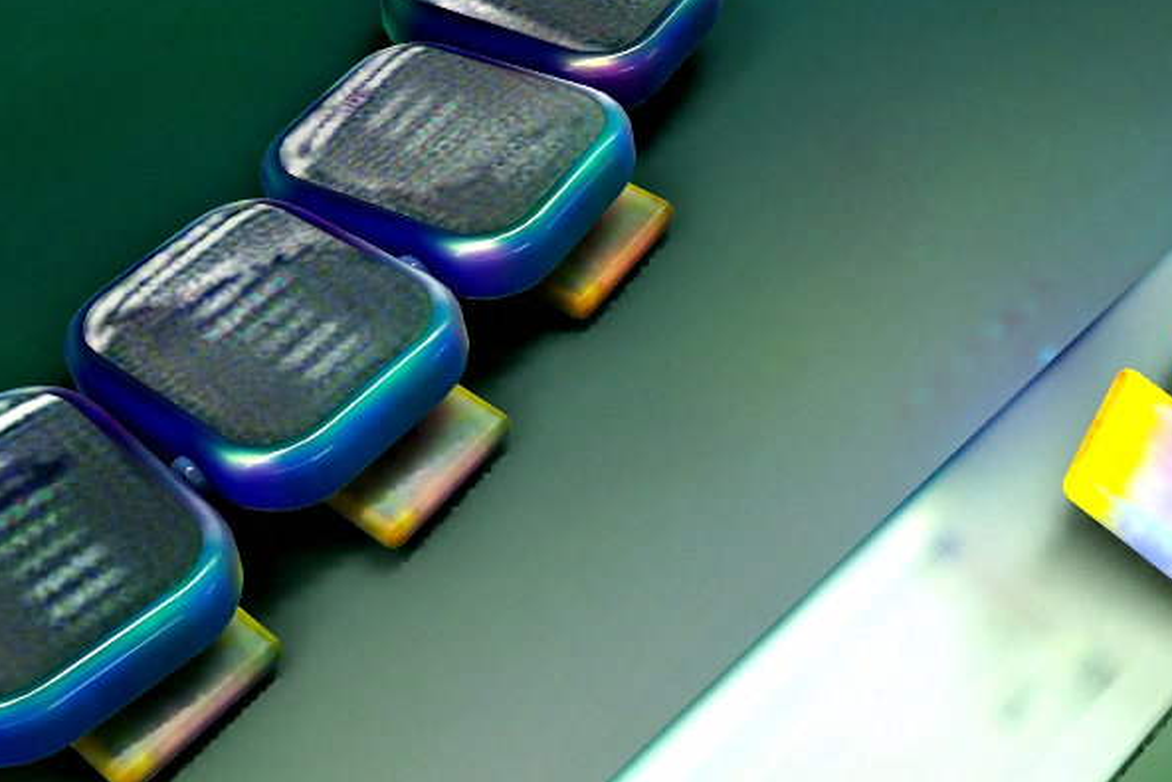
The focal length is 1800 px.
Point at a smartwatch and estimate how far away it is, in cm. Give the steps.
Position in the image: (242, 313)
Opposite edges: (153, 449), (378, 249)
Apparent span = √((378 - 153)² + (449 - 249)²) = 301 px
Real span ≈ 4.1 cm
Distance = focal length × real span / apparent span = 1800 × 4.1 / 301 = 24.5 cm
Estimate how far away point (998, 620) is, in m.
0.241
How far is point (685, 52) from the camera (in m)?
0.287
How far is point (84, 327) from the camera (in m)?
0.246
